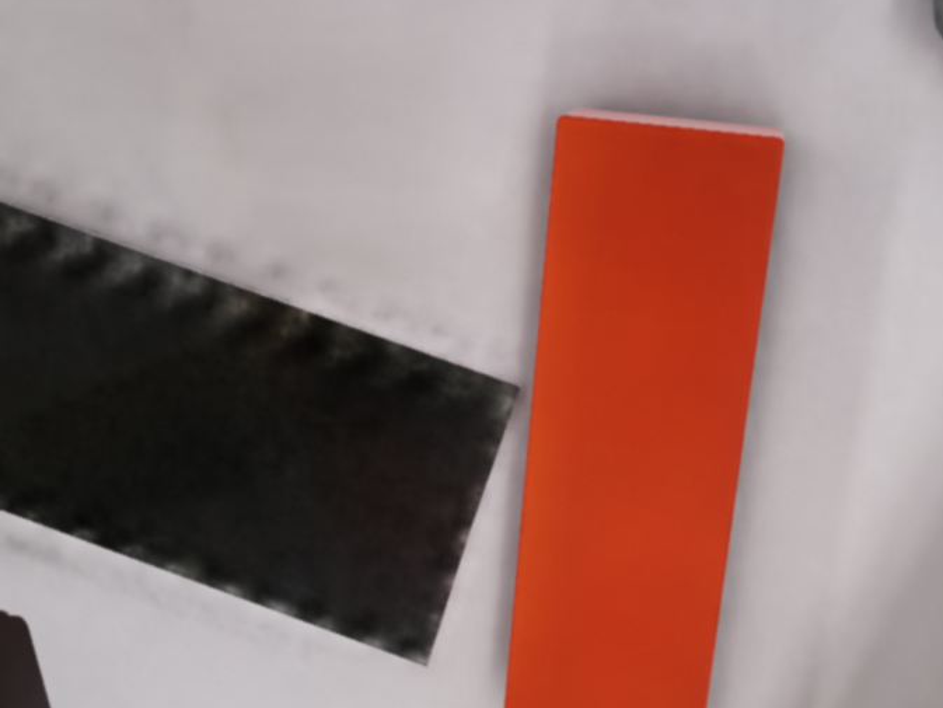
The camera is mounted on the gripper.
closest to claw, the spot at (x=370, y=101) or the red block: The red block.
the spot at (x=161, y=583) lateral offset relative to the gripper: Left: 2 inches.
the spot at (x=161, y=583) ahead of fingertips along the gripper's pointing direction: 3 inches.
